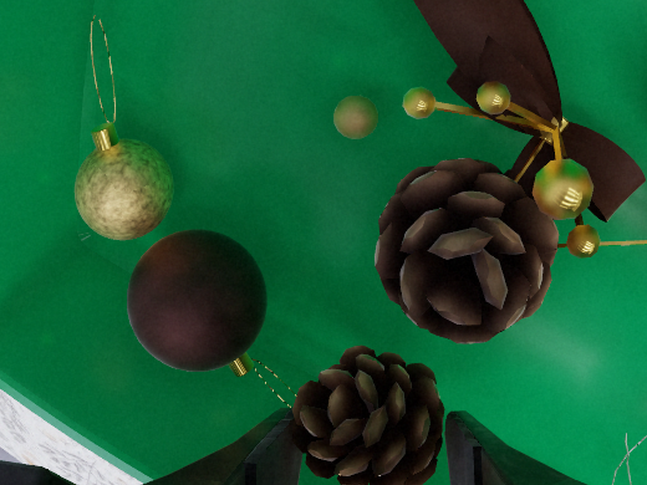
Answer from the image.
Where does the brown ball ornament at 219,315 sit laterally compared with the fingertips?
Left by 38 mm
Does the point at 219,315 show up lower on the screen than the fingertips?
No
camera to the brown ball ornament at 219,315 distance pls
128 mm
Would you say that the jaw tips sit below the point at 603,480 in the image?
No
